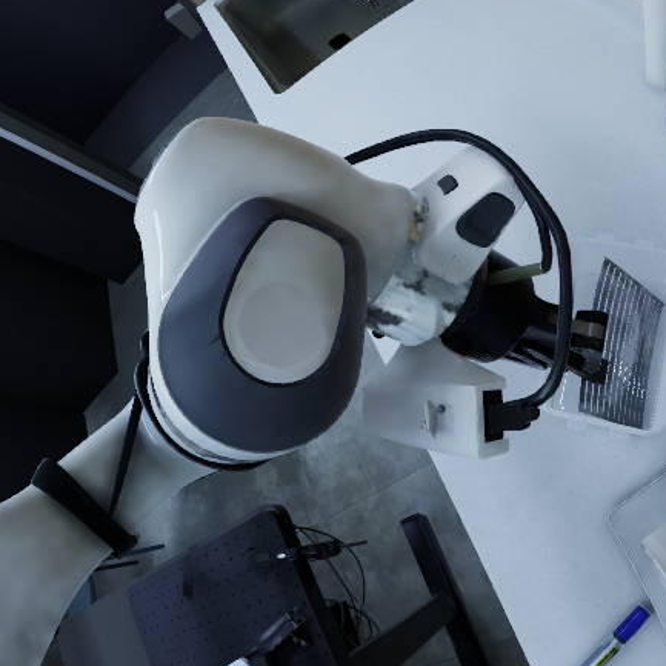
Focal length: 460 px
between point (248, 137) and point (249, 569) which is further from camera point (249, 569)
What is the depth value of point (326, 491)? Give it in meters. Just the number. 1.493
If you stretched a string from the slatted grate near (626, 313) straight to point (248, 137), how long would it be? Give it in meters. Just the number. 0.346
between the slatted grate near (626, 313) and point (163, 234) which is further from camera slatted grate near (626, 313)
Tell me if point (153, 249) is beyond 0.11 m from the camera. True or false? True.
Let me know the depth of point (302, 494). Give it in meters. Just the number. 1.542
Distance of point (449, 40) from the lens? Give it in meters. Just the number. 0.647
